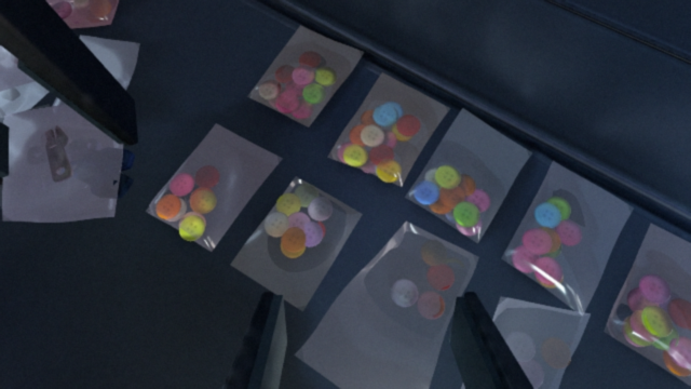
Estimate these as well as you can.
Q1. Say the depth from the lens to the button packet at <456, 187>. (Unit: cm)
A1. 20.6

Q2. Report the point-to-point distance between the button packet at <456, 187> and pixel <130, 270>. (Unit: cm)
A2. 19.6

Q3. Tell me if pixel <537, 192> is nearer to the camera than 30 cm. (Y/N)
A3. Y

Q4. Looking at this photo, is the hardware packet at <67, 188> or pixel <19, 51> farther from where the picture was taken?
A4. hardware packet at <67, 188>

